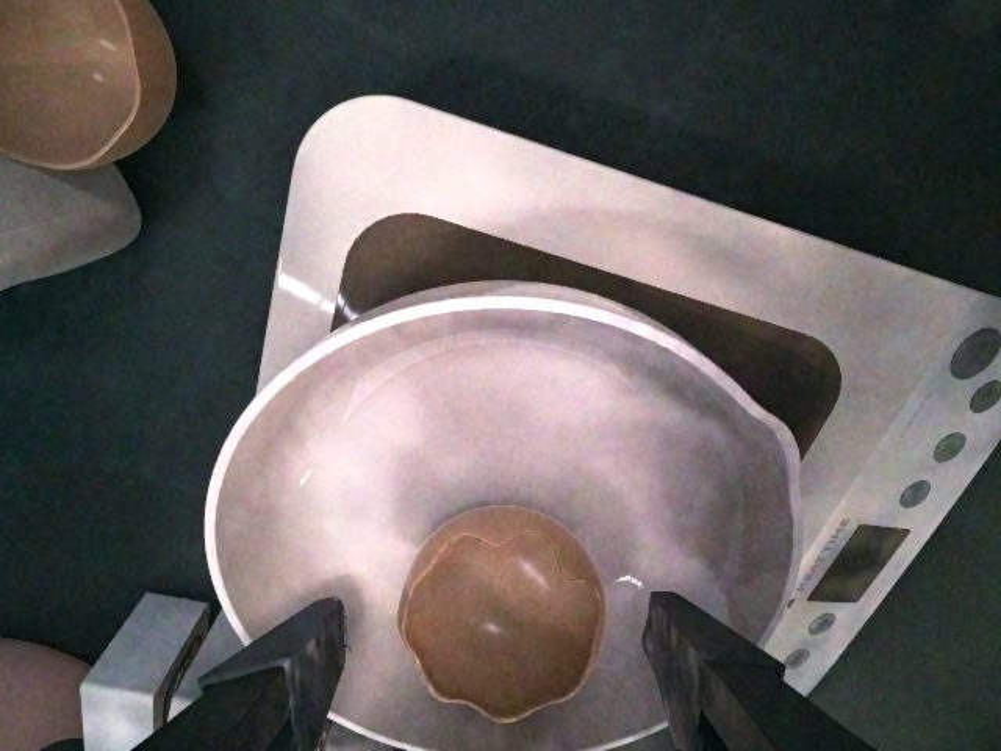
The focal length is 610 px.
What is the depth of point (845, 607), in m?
0.177
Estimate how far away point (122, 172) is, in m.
0.153
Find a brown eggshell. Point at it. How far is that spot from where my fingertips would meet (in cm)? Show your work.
Where the fingertips would meet: at (494, 626), depth ≈ 13.1 cm
Brown eggshell: at (534, 628), depth ≈ 15.0 cm
Ahead = object depth - fingertip depth = 15.0 - 13.1 = 1.9 cm
Right of the fingertips ≈ 0.9 cm
Down from the fingertips ≈ 0.8 cm
Total distance = √(ahead² + right² + down²) = √(1.9² + 0.9² + 0.8²) = 2.2 cm
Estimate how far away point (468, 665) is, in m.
0.146
